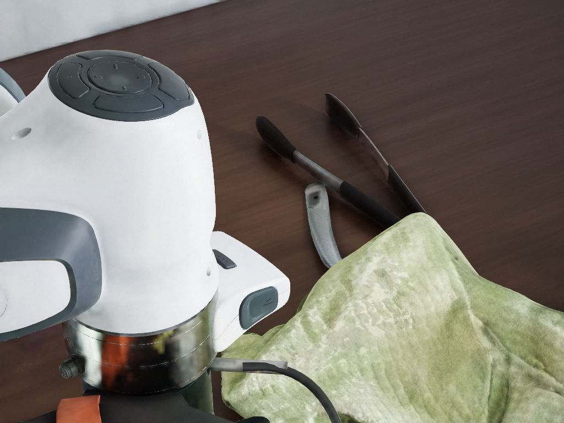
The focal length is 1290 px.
So how far away from us is pixel (434, 401) in this picture (feet)?

3.3

What's the distance from my viewpoint to the utensil at (316, 206) (feet)?

4.2

Estimate how far from the lens pixel (330, 96) is. Use feet.

4.6

Which one's further back, pixel (520, 156) or pixel (202, 152)?

pixel (520, 156)

